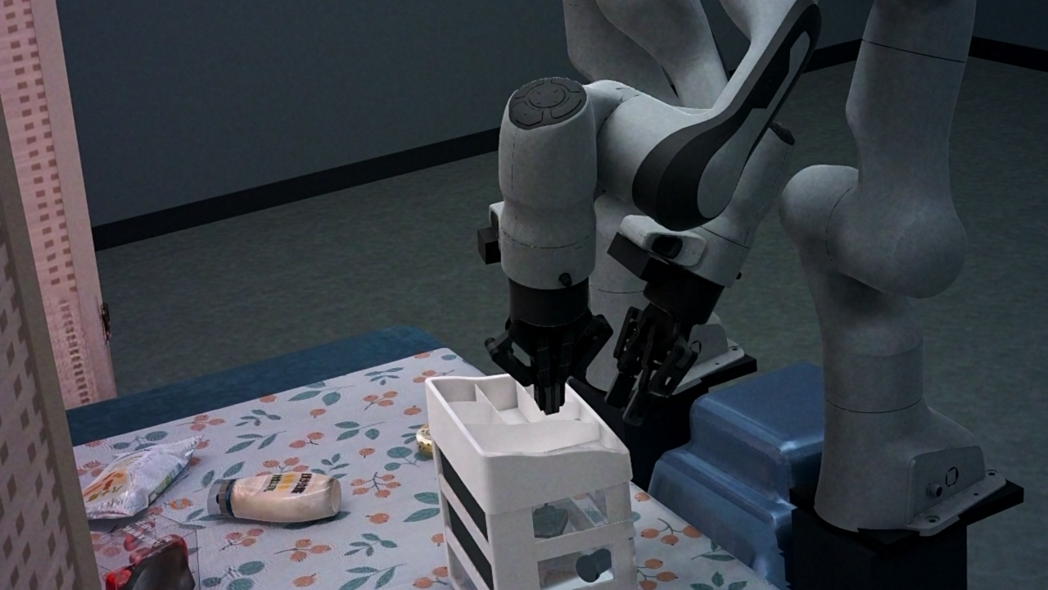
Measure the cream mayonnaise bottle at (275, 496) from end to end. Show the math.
Real span ≈ 13.4 cm
Edge pixels: (230, 496), (341, 496)
Span in the image = 341 - 230 = 111 px
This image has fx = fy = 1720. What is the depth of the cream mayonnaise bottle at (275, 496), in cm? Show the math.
Distance = focal length * real span / span in the image = 1720 * 13.4 / 111 = 207.6 cm
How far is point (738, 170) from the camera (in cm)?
153.5
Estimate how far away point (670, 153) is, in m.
1.497
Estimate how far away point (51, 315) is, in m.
2.476
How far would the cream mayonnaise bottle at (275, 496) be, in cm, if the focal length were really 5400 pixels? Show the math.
Distance = focal length * real span / span in the image = 5400 * 13.4 / 111 = 651.9 cm
